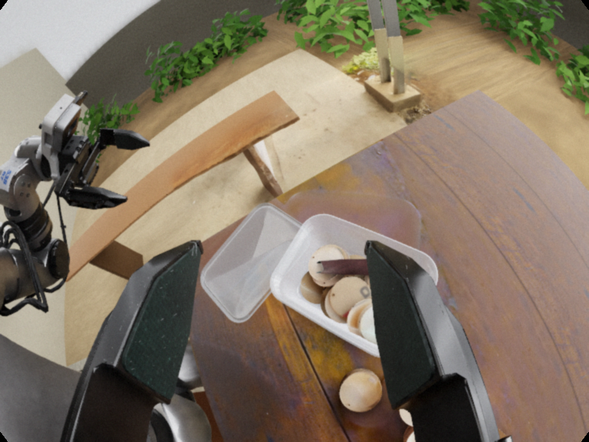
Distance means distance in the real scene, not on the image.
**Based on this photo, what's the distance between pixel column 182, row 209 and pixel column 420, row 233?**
1.610 m

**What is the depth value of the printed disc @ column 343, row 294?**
0.278 m

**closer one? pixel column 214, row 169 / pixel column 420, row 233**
pixel column 420, row 233

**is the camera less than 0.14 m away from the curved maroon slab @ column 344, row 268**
nope

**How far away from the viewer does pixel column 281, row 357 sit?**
0.292 m

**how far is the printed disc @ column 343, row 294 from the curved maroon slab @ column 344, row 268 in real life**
0.031 m

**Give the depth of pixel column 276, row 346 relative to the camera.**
0.301 m

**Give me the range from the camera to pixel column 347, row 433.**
0.219 m

